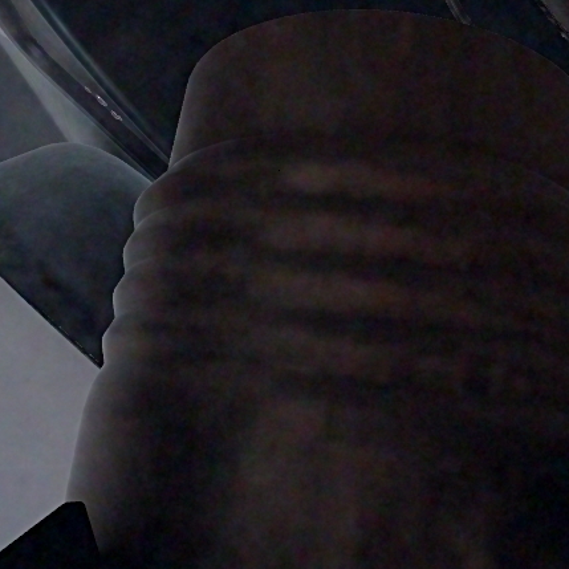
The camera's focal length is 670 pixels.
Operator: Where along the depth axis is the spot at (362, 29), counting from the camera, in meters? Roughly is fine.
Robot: 0.13
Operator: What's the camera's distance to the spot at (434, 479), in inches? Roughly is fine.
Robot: 4
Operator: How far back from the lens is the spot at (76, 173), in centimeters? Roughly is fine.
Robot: 37
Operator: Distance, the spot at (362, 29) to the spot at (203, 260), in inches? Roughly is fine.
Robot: 2
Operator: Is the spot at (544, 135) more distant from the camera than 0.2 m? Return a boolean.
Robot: false
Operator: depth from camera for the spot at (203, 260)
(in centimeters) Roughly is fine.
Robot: 12
